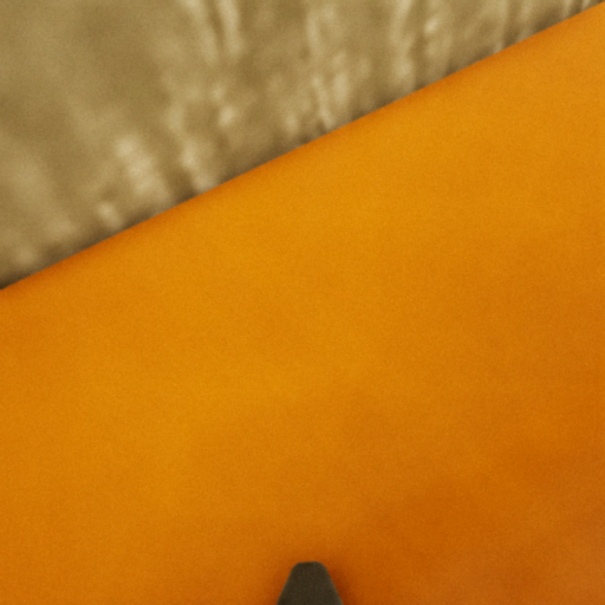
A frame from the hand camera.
| point (215, 362) depth from viewpoint | 5 inches |
| lateral and vertical TCP move to point (347, 293) | right: 0 inches, up: 1 inch |
| Euclidean distance to point (26, 83) from fingertips | 4 inches |
| Up/down (gripper camera) from the tool axis to point (215, 362) | up |
| depth at point (347, 293) | 6 inches |
